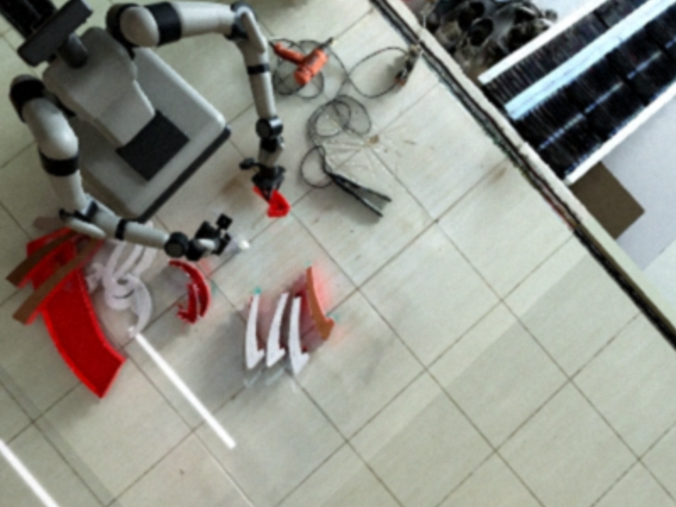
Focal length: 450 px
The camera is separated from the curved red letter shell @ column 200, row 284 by 1.63 m.
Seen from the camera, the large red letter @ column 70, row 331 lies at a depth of 1.55 m.
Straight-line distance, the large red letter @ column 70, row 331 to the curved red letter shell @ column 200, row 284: 0.49 m.
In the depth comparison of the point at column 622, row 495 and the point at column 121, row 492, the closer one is the point at column 121, row 492.
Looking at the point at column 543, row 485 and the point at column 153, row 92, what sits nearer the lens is the point at column 153, row 92.
